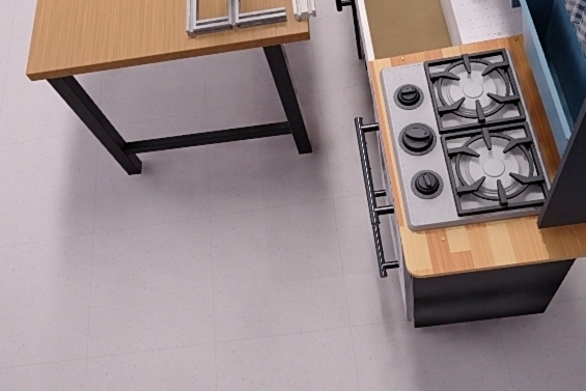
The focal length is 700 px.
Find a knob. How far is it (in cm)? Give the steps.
Pixel: (423, 140)
Opposite edges: (406, 127), (428, 149)
Span in pixels = √((428 - 406)² + (149 - 127)²) = 31 px
Actual span ≈ 4.8 cm
Depth = focal length × actual span / span in pixels = 700 × 4.8 / 31 = 108.4 cm
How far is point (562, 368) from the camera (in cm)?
139.1
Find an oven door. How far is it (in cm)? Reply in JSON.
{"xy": [405, 280], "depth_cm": 121.8}
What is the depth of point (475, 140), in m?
1.07
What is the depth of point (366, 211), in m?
1.64
